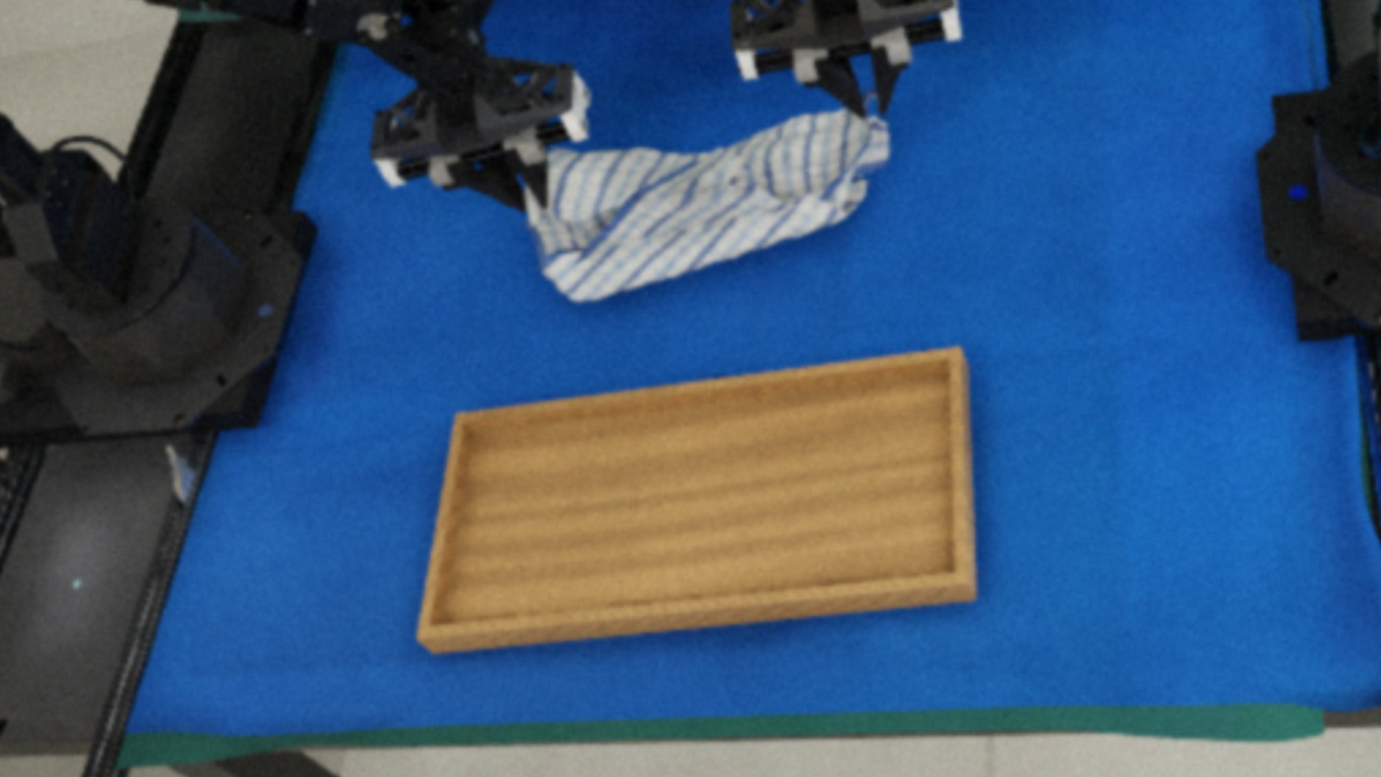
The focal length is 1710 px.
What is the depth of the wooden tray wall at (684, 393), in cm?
123.2
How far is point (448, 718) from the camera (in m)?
1.112
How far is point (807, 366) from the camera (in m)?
1.202
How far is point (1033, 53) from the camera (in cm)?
131.7
